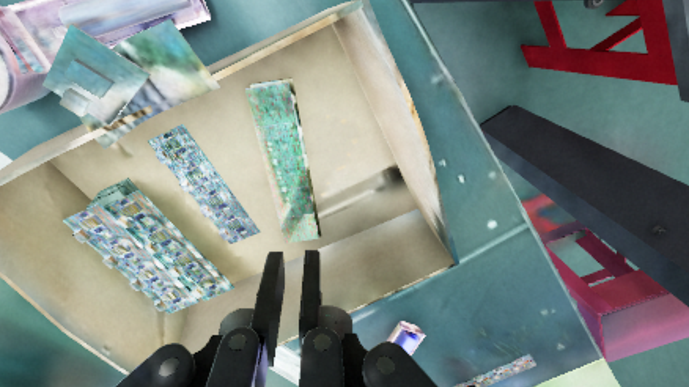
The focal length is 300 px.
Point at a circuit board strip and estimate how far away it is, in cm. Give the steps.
Pixel: (296, 211)
Edge pixels: (264, 164), (306, 157)
Apparent size = √((306 - 264)² + (164 - 157)²) = 43 px
True size ≈ 3.4 cm
Distance = focal length × true size / apparent size = 300 × 3.4 / 43 = 23.7 cm
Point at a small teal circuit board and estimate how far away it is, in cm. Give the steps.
Pixel: (117, 85)
Edge pixels: (59, 102), (182, 35)
Apparent size = √((182 - 59)² + (102 - 35)²) = 140 px
True size ≈ 5.3 cm
Distance = focal length × true size / apparent size = 300 × 5.3 / 140 = 11.4 cm
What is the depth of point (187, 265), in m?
0.24
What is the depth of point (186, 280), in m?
0.24
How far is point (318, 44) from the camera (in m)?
0.20
